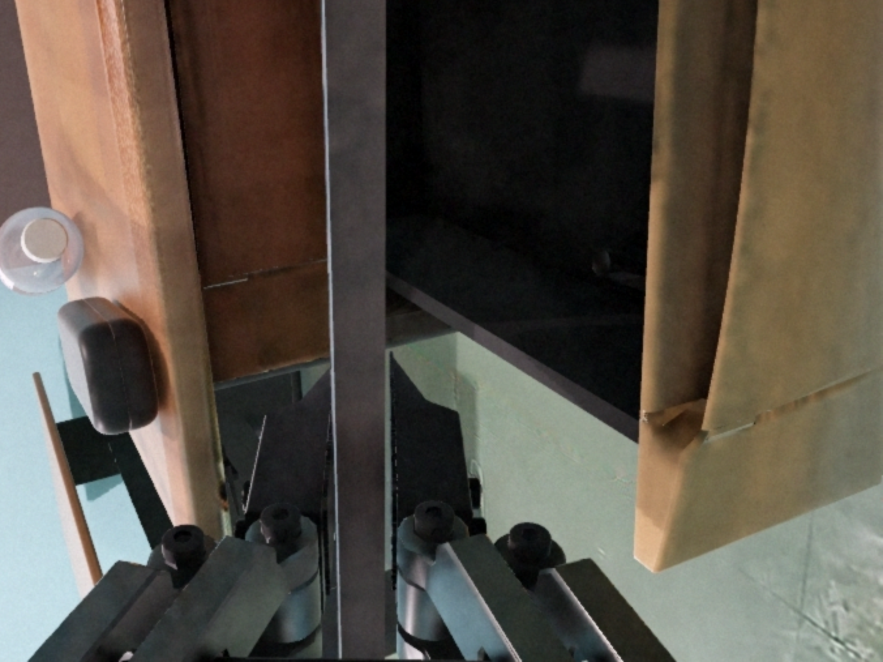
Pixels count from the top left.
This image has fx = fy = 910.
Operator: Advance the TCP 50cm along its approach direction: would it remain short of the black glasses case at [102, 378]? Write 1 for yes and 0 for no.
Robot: 0
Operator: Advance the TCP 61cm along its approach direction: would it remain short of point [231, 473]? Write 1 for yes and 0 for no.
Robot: 0
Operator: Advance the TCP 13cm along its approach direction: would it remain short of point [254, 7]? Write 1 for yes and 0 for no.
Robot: 1
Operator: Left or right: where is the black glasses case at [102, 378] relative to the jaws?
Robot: left
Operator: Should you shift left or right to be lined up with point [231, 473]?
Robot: left
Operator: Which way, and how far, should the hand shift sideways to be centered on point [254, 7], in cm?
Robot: 6.0 left
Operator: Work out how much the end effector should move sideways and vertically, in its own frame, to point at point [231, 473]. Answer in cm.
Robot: 8.3 left, 22.6 down
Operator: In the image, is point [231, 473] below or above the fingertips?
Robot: below
